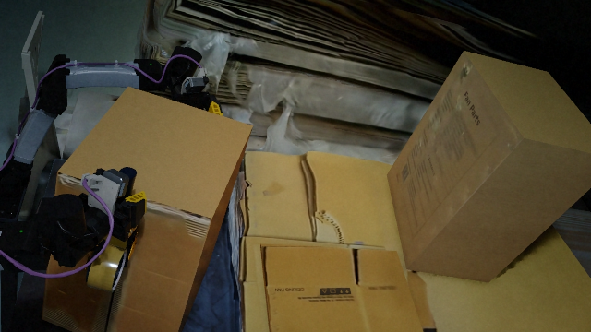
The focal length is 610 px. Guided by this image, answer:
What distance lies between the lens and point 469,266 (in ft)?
5.59

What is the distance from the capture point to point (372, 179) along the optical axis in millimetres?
1982

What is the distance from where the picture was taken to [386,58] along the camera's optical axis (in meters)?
1.90

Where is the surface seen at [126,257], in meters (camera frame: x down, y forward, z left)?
(0.184, 1.220, 0.339)

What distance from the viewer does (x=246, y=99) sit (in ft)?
6.41

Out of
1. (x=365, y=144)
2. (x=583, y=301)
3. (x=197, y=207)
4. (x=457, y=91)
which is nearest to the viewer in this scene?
(x=197, y=207)

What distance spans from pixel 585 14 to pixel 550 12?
116mm

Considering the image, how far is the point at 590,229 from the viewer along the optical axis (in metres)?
2.19

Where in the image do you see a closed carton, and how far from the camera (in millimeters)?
(532,145), 1391 millimeters

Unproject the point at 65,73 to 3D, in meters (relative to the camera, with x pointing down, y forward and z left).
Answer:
(-0.230, 1.509, 0.571)

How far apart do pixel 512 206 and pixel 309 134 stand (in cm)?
75.1

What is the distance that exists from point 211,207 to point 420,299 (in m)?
0.70

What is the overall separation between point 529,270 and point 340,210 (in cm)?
61.1

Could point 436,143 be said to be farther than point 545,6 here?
No

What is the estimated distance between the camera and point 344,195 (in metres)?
1.89

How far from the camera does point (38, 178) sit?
2.53 m

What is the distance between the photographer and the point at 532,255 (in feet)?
6.31

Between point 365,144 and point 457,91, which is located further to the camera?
point 365,144
